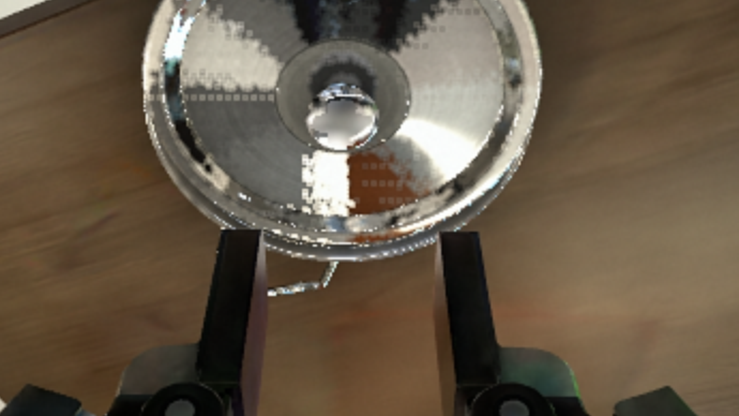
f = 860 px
**Which is farther away in this picture, the spot at <95, 131> or the spot at <155, 104>?
(A) the spot at <155, 104>
(B) the spot at <95, 131>**
(B) the spot at <95, 131>

**So how much further back is the spot at <600, 389> than the spot at <609, 35>, then?
(A) 0.177 meters
(B) 0.096 meters
(C) 0.029 meters
(D) 0.053 meters**
(B) 0.096 meters

**Compute the depth difference, the spot at <315, 277> minus the spot at <607, 95>.
(A) 0.011 meters
(B) 0.044 meters
(C) 0.089 meters
(D) 0.022 meters**
(B) 0.044 meters

**I'd like the distance from the camera to the spot at <630, 69>.
(A) 0.247 meters
(B) 0.483 meters**
(A) 0.247 meters

**Any idea how far the spot at <315, 277> is from the spot at <630, 69>?
(A) 0.030 meters
(B) 0.123 meters
(C) 0.249 meters
(D) 0.061 meters**
(B) 0.123 meters

